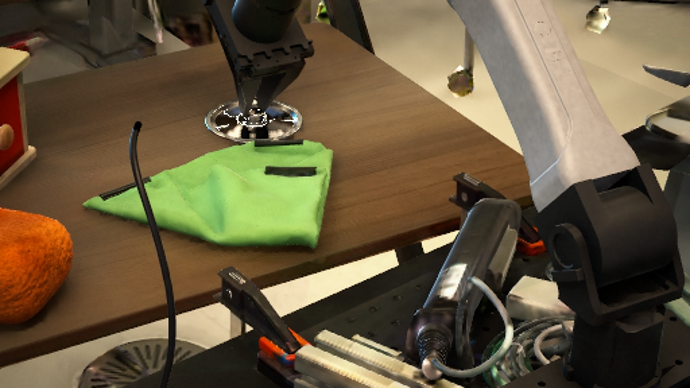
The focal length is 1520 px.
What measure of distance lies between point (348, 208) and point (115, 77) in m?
0.363

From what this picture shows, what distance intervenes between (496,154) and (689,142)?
32.2 centimetres

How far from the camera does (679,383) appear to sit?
3.562ft

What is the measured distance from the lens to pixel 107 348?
2.402 m

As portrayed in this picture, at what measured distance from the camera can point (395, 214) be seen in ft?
4.542

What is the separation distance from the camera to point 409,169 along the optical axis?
1462mm

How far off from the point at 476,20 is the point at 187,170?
0.436m

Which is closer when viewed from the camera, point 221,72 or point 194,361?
point 194,361

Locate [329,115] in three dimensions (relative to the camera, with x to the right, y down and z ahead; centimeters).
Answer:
(-1.6, -8.1, 155.7)

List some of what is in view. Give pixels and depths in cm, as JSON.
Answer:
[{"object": "green cloth", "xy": [272, 198], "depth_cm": 136.6}]

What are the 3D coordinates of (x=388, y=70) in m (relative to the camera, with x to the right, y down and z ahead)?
(0.048, -0.135, 1.657)

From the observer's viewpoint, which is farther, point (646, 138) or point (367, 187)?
point (367, 187)

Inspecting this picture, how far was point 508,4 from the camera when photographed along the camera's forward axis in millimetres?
1068

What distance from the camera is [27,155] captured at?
4.724 feet

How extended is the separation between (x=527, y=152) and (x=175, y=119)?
0.556 m

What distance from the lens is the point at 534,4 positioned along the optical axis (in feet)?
3.522

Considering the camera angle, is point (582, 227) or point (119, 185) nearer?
point (582, 227)

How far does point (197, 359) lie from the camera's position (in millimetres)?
1171
